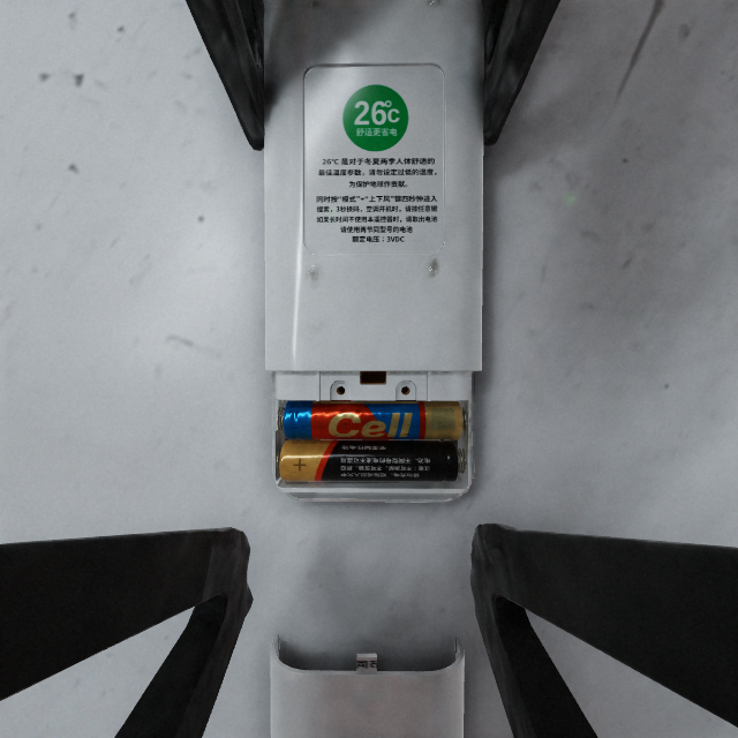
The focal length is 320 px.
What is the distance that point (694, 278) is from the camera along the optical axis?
0.297 feet

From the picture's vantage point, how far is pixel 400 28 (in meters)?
0.071

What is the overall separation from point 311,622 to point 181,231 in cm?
12.1

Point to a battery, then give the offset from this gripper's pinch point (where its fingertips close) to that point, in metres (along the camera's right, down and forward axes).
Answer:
(326,460), offset (-0.009, -0.020, 0.006)

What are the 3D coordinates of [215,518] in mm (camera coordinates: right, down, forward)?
(-46, 44, 93)

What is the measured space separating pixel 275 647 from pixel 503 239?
5.25 inches

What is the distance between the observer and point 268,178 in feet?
0.248

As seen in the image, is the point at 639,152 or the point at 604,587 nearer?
the point at 604,587

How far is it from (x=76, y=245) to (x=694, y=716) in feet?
0.750

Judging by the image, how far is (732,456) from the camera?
0.092 metres

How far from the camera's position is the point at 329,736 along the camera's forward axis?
0.269 feet

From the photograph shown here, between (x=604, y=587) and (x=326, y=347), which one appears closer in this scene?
(x=604, y=587)

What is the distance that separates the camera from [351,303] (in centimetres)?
7.2

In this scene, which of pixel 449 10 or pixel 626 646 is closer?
pixel 626 646

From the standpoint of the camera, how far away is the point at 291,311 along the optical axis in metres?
0.073

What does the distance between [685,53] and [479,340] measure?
10.4 centimetres

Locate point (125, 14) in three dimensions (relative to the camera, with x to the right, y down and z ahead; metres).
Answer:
(-0.070, -0.101, 0.090)

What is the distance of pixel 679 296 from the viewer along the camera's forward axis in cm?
9.1
